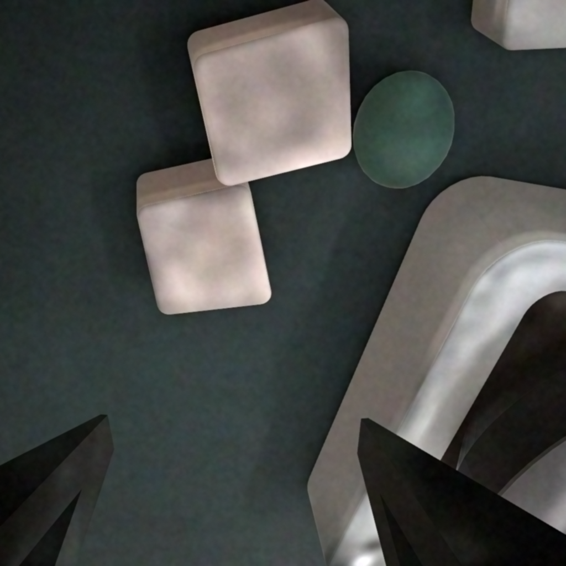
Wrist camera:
How much distance lies between pixel (205, 305) and the pale block seen at (295, 119), point to point? No need to be exact. Write numbers in words. three inches
The pale block seen at (295, 119) and pixel (330, 492): which one is nearer to the camera? the pale block seen at (295, 119)
Estimate the distance from the camera to pixel (205, 305). No need to be exact. Write numbers in words. eight inches
Is the camera more than 5.7 inches away from pixel (537, 198)? Reply YES or NO. YES
